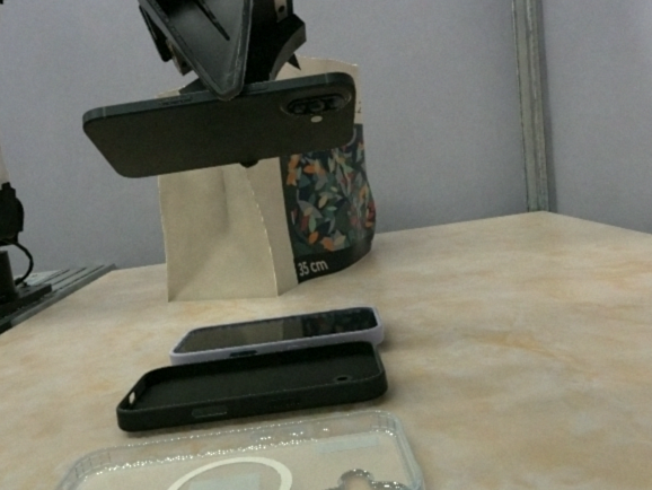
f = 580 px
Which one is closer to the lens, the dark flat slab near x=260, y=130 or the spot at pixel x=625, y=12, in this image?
dark flat slab near x=260, y=130
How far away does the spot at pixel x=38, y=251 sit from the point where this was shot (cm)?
98.4
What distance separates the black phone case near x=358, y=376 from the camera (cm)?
34.0
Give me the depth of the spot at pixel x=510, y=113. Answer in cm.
98.2
